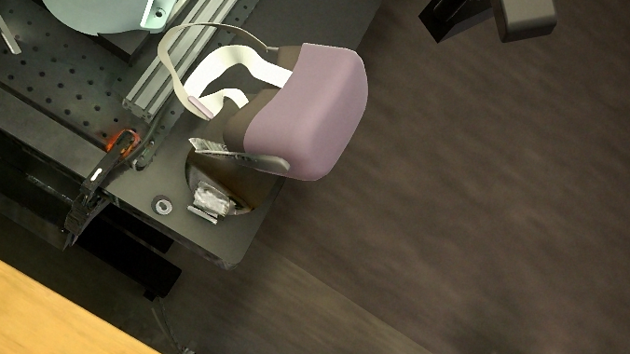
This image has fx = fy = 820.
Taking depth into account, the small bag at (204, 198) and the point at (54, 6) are 11 inches apart.
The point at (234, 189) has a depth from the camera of 40 inches.
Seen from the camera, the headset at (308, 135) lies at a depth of 33 inches.
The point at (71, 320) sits 34 inches from the camera.
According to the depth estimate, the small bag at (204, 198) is 39 inches from the camera.
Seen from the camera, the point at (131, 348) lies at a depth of 34 inches.
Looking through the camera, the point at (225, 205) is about 39 inches away.
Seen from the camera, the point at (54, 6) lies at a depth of 38 inches.
